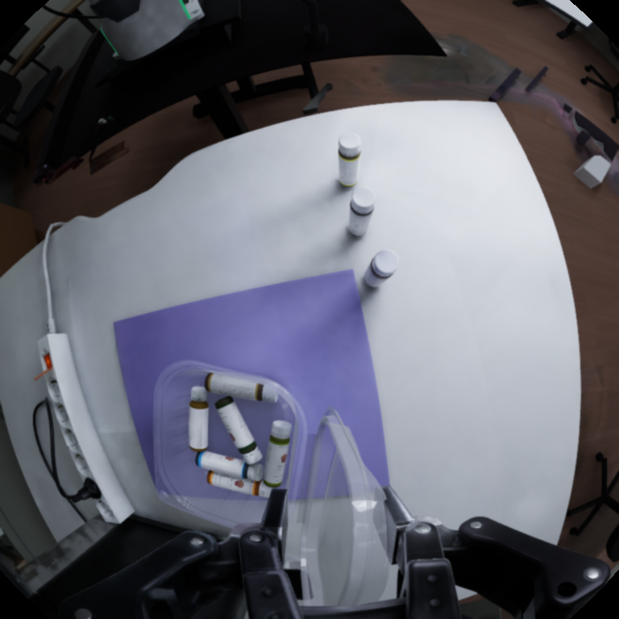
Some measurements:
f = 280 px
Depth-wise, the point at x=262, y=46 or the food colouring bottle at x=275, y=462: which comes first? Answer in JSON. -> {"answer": "food colouring bottle at x=275, y=462"}
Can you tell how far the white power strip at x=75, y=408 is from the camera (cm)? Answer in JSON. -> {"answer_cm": 30.4}
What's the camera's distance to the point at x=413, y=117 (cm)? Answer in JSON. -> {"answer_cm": 29.3}
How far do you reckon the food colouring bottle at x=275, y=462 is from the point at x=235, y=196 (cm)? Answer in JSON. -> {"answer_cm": 31.0}
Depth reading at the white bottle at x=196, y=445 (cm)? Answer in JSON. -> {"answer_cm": 27.6}
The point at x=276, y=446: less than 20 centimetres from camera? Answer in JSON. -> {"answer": false}
